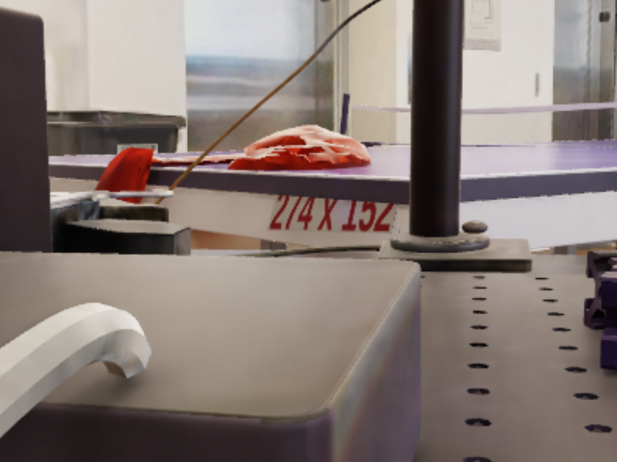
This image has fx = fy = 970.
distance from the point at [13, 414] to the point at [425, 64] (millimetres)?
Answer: about 482 millimetres
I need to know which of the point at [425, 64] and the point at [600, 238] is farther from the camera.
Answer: the point at [600, 238]
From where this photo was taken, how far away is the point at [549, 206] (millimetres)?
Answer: about 1083 millimetres
